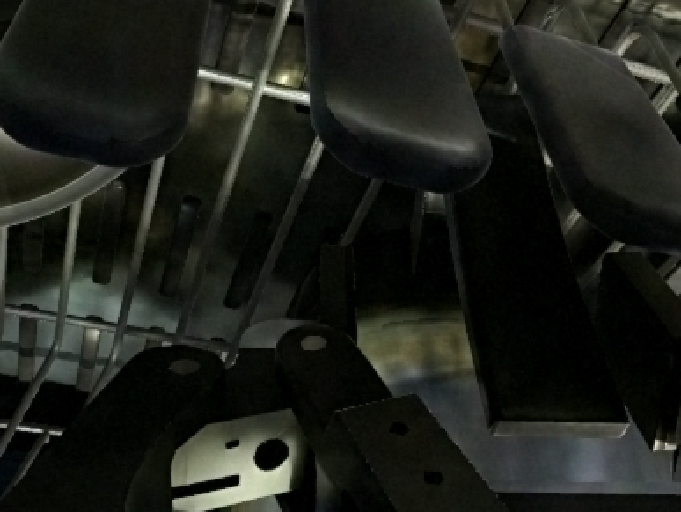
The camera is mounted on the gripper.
- 3D distance between point x=521, y=484 and point x=613, y=435 (millimeters): 54
- deeper object, point x=657, y=127 vs point x=266, y=118: point x=266, y=118
- point x=521, y=484 z-depth (millimeters): 103
- nearer item, point x=157, y=402 vs point x=613, y=435: point x=157, y=402
- point x=523, y=414 camera range (millimeters): 148
- lens-to-point x=527, y=319 distance (millimeters): 168
